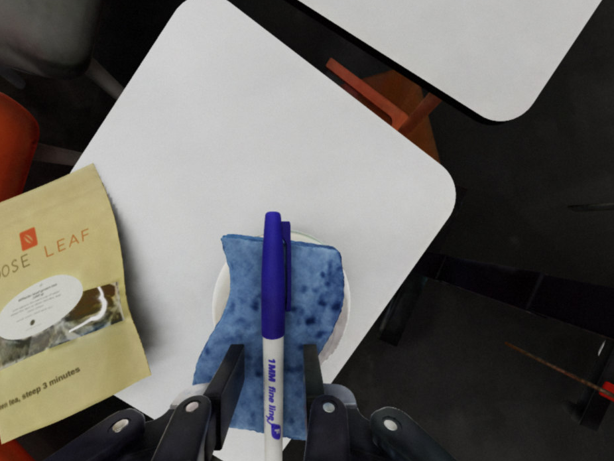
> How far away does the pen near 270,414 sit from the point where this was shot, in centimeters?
From where the picture was taken, the pen near 270,414 is about 11.0 cm away.
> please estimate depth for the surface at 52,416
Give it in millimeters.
The camera is separated from the surface at 52,416 by 158 mm.
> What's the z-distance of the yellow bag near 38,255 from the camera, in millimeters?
The depth of the yellow bag near 38,255 is 197 mm.
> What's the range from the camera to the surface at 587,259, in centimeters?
The depth of the surface at 587,259 is 93.2 cm.
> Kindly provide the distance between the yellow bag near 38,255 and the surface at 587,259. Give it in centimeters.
The yellow bag near 38,255 and the surface at 587,259 are 158.3 cm apart.
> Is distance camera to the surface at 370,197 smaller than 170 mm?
no
